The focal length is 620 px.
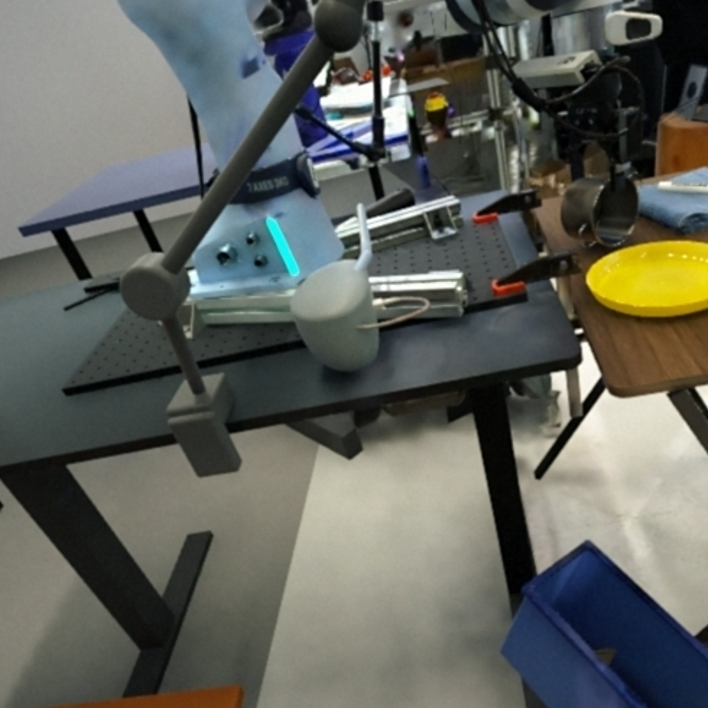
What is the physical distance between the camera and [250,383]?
756 millimetres

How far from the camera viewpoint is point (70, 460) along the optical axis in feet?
2.413

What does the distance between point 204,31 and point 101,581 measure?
99.9 cm

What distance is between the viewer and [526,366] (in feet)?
2.065

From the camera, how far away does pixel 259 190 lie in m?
0.802

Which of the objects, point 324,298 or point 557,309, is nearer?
point 324,298

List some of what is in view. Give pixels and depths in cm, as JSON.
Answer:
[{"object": "blue towel", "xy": [681, 213], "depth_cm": 86.5}, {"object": "yellow plate", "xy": [707, 281], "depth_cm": 72.6}, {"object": "metallic pot", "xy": [598, 207], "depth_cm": 93.2}]

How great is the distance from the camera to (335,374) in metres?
0.720

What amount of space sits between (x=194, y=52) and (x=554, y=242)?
0.558m

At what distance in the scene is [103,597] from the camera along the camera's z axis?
1.257 meters

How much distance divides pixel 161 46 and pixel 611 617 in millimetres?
865

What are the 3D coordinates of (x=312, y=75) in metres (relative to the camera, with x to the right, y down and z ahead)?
(-0.022, -0.167, 0.400)

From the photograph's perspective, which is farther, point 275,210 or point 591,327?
point 275,210

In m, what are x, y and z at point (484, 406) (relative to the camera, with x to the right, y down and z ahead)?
(0.208, 0.084, 0.956)

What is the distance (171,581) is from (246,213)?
103.7 cm

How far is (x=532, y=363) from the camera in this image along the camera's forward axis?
630 mm

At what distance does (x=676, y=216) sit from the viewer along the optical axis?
2.839ft

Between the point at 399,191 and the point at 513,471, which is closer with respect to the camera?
the point at 513,471
